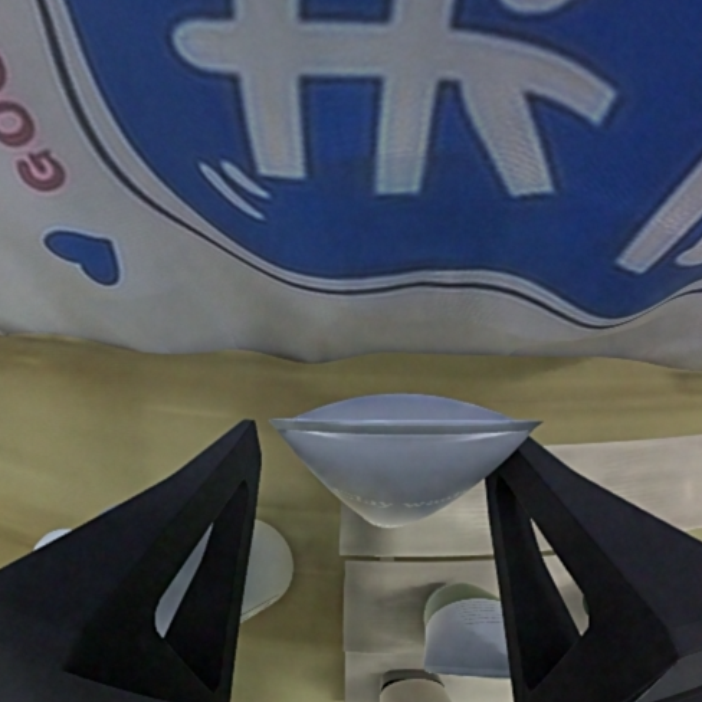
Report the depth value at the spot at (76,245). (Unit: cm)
approx. 22.7 centimetres
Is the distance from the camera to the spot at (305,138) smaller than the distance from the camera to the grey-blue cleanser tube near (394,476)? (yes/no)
no
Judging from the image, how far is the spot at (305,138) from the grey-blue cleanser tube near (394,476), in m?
approx. 0.105 metres
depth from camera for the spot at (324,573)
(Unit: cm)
approx. 29.9 centimetres
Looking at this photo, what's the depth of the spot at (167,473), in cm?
approx. 32.8 centimetres
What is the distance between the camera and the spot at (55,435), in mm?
approx. 341 millimetres
